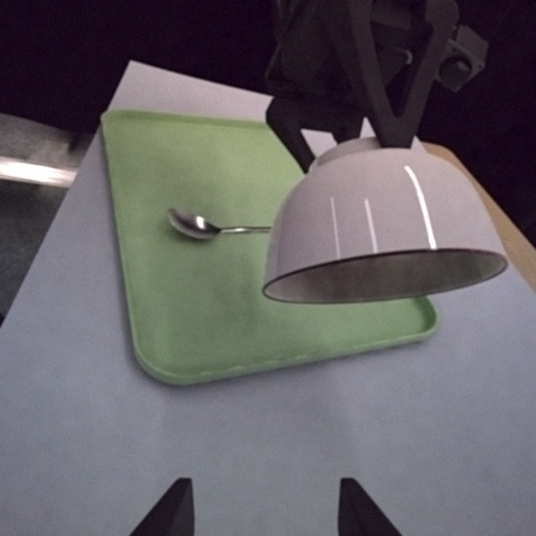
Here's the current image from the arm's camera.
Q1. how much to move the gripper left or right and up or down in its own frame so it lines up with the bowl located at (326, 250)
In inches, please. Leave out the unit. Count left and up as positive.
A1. [-0.9, +1.4]

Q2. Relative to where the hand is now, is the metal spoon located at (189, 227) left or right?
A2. left

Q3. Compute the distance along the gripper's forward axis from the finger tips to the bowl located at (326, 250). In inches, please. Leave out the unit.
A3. 3.2

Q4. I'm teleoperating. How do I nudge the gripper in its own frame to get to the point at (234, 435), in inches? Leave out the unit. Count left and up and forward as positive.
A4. [+0.8, -3.9, +5.3]

